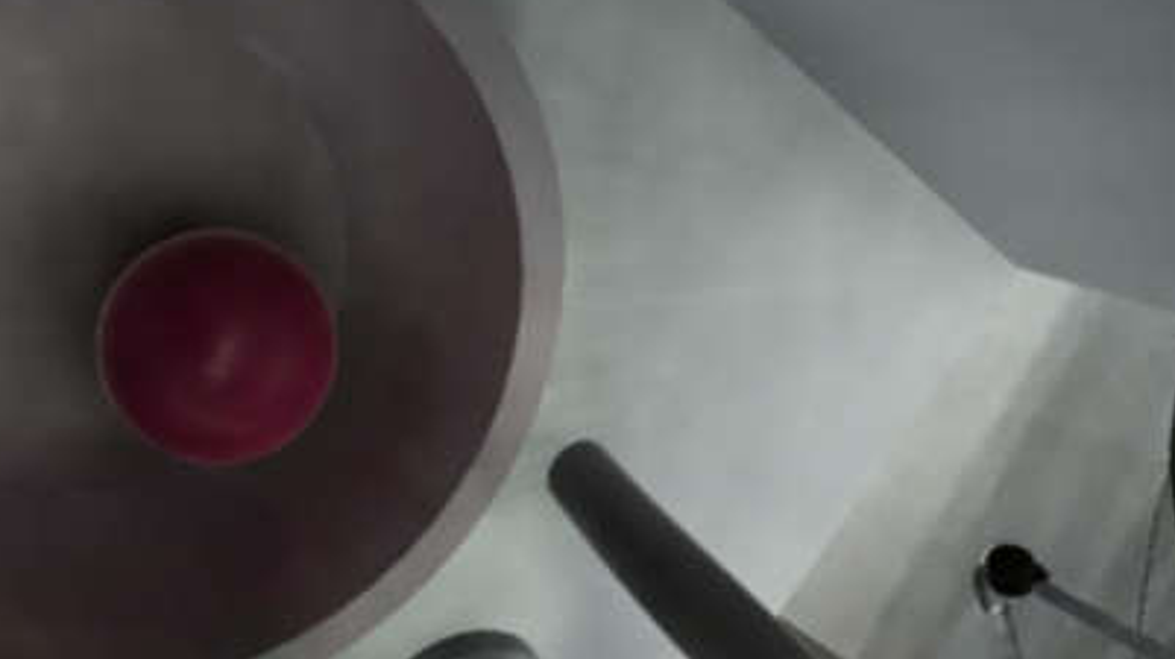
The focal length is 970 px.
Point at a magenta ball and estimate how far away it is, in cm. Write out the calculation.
Position in the image: (244, 320)
Edges: (97, 348), (336, 348)
Span in pixels = 336 - 97 = 239 px
Physical span: about 4.7 cm
Depth = focal length * physical span / span in pixels = 970 * 4.7 / 239 = 19.1 cm
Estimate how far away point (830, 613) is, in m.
1.130
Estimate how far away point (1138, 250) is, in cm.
21.0
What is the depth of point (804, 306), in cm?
24.1
